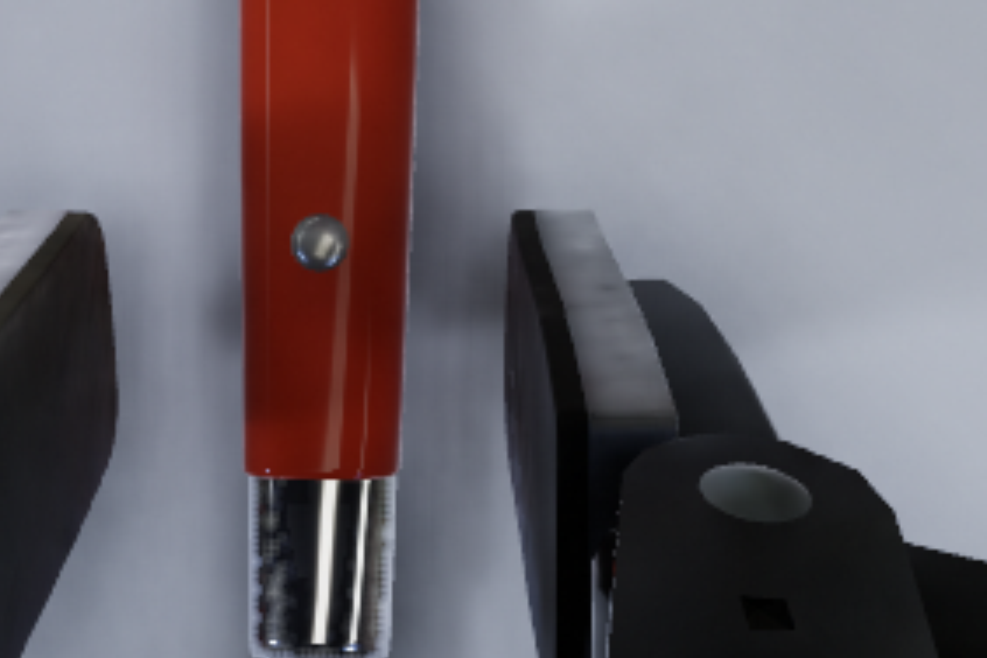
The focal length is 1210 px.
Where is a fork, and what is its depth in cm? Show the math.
Pixel: (337, 425)
Edge pixels: (241, 186), (412, 190)
Apparent span = sqrt((412 - 241)^2 + (190 - 186)^2) = 171 px
Physical span ≈ 1.5 cm
Depth = focal length * physical span / apparent span = 1210 * 1.5 / 171 = 10.6 cm
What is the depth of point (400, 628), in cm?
11.0
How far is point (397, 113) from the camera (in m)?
0.10
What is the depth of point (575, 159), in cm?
11.5
